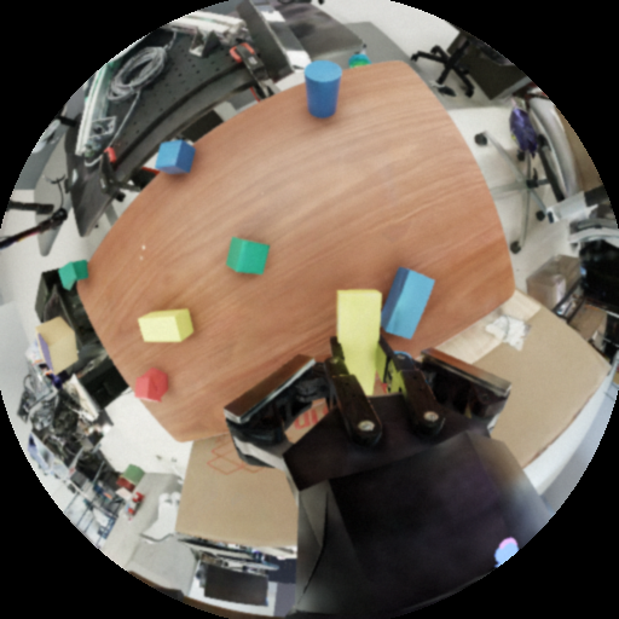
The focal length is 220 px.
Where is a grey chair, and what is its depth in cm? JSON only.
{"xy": [522, 179], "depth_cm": 58.9}
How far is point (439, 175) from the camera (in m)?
0.172
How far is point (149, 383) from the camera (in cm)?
21.7
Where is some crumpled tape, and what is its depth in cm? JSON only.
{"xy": [508, 327], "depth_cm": 19.7}
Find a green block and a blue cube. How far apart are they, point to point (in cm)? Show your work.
Green block: at (247, 261), depth ~ 19.2 cm
Blue cube: at (172, 160), depth ~ 15.0 cm
Offset in the image plane ~ 12.7 cm
Depth offset = 19.2 - 15.0 = 4.2 cm
Distance = sqrt(offset in the image plane**2 + depth offset**2) = sqrt(12.7**2 + 4.2**2) = 13.4 cm
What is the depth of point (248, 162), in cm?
17.8
